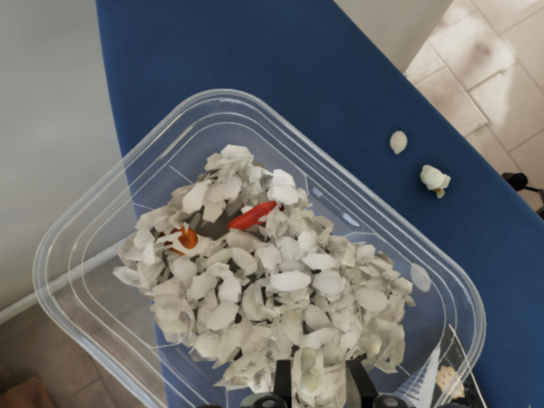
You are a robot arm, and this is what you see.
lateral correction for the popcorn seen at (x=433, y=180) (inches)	right by 3
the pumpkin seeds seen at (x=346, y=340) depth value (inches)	6
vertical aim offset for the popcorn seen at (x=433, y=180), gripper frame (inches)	up by 4
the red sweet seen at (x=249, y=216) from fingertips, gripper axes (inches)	left by 1, up by 3 and forward by 0
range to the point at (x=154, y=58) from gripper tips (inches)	10
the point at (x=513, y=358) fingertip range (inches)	6
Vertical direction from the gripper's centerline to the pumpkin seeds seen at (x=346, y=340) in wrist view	up
